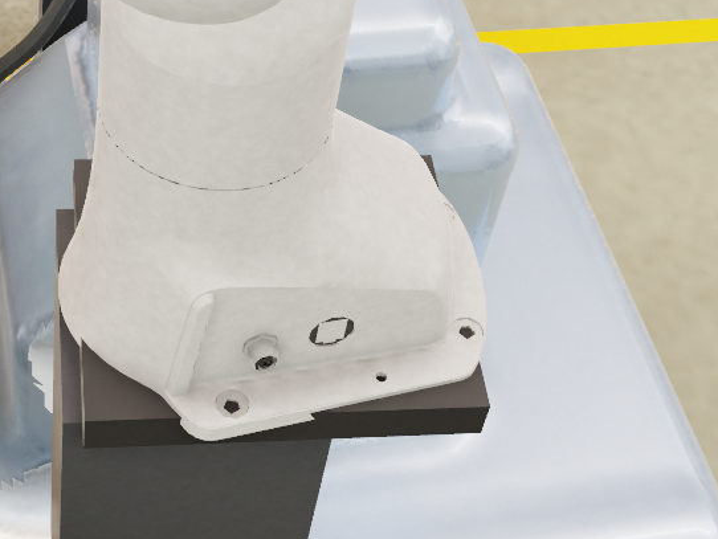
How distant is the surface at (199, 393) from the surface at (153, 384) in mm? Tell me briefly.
Approximately 23 mm.
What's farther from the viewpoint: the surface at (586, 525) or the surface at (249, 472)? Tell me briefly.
The surface at (586, 525) is deeper.
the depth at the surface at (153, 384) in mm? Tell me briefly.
Approximately 824 mm.
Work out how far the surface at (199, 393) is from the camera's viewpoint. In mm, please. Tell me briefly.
That's 824 mm.
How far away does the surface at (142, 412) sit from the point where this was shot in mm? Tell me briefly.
The surface at (142, 412) sits about 818 mm away.
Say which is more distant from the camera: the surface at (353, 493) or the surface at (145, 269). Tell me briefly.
I'd go with the surface at (353, 493).
